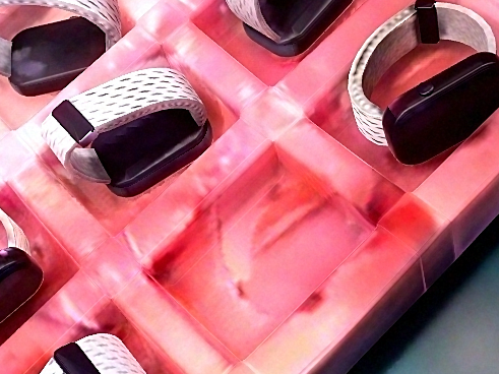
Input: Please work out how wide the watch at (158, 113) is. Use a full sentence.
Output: To fit around the watch at (158, 113), the fingers should spread 6 cm.
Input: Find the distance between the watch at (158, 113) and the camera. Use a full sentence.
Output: The range from the camera to the watch at (158, 113) is 45 cm.
